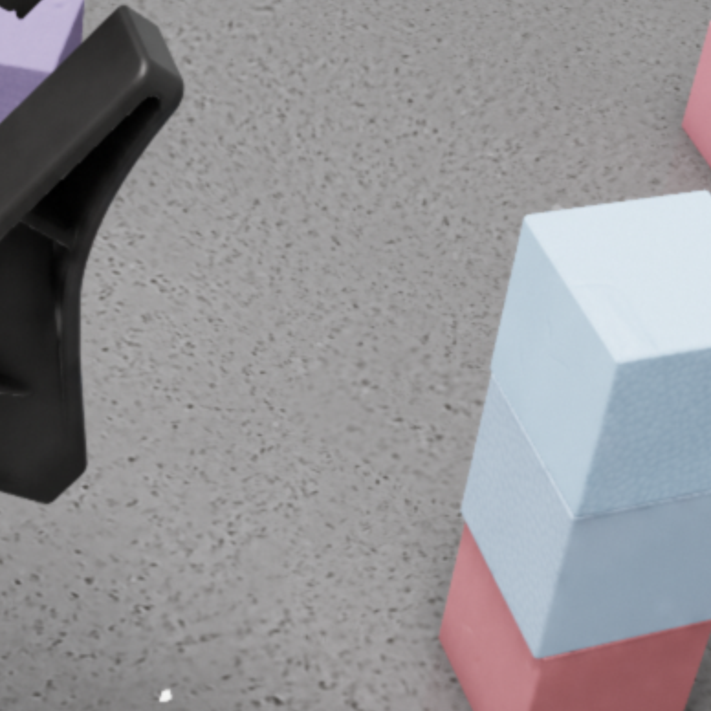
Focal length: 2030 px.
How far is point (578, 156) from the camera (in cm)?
83.3
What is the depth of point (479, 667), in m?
0.586
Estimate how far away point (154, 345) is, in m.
0.699
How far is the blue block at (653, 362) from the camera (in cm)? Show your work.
Real span ≈ 7.7 cm
Opposite edges: (621, 201), (680, 496)
Span in pixels = √((680 − 621)² + (496 − 201)²) = 301 px
Distance from the camera = focal length × real span ÷ span in pixels = 2030 × 7.7 ÷ 301 = 51.9 cm
